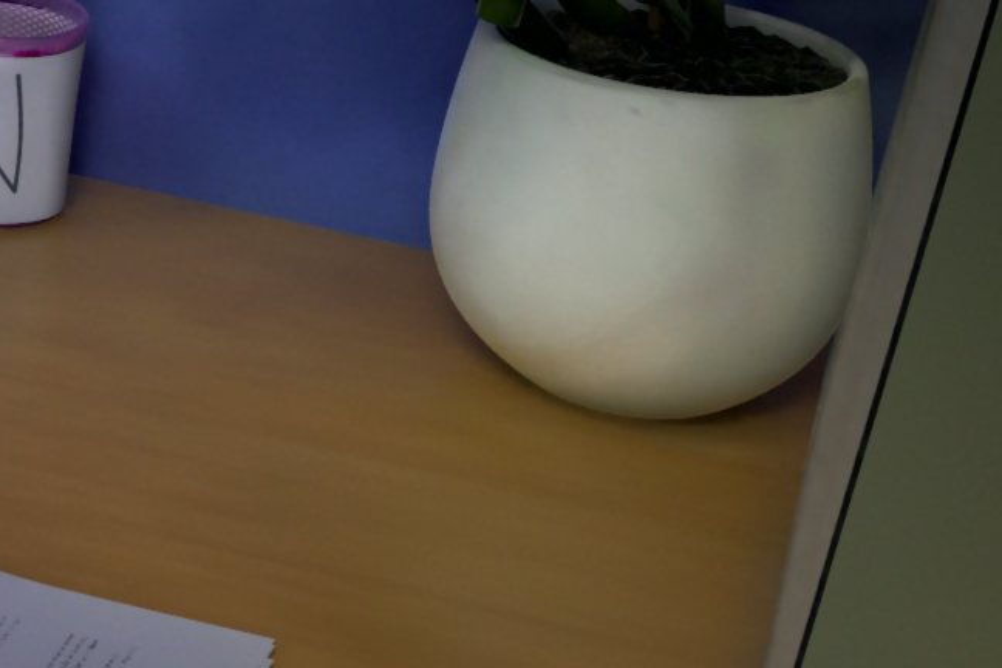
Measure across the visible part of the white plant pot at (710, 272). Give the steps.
Actual size ≈ 18.9 cm
Opposite edges: (429, 209), (870, 209)
Apparent size = 870 - 429 = 441 px
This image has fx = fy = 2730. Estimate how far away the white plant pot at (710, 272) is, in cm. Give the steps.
Distance = focal length * actual size / apparent size = 2730 * 18.9 / 441 = 117.0 cm
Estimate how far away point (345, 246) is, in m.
1.351
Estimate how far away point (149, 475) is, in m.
1.087
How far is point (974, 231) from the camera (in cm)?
69.9
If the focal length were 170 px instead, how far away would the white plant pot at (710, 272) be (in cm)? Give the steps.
Distance = focal length * actual size / apparent size = 170 * 18.9 / 441 = 7.3 cm
